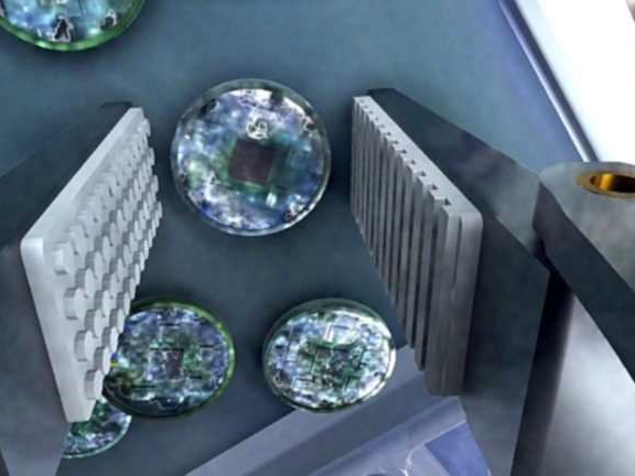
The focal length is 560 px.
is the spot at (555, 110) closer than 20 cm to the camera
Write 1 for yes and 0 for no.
1

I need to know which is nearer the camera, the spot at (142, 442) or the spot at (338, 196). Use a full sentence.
Weighing the spot at (142, 442) against the spot at (338, 196) for camera distance, the nearer is the spot at (338, 196).

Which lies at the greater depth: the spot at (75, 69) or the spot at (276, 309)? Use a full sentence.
Ranking the spot at (75, 69) and the spot at (276, 309) by depth, the farther comes out as the spot at (276, 309).

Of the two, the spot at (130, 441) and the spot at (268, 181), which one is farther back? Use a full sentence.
Comparing the spot at (268, 181) and the spot at (130, 441), the more distant object is the spot at (130, 441).

